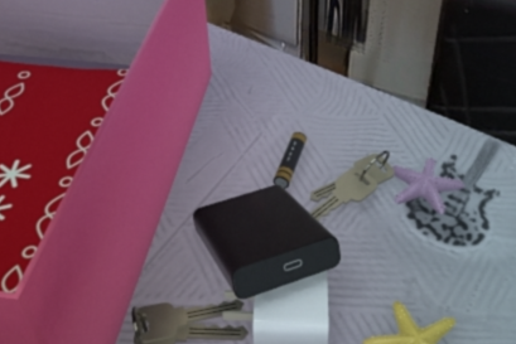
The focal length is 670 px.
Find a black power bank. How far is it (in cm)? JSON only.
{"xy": [251, 262], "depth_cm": 31.5}
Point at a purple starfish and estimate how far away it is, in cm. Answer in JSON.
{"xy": [425, 182], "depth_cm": 40.9}
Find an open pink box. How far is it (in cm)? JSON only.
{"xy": [144, 8], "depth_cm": 46.2}
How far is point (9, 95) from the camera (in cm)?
46.5
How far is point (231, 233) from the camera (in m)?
0.34
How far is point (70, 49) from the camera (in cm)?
49.6
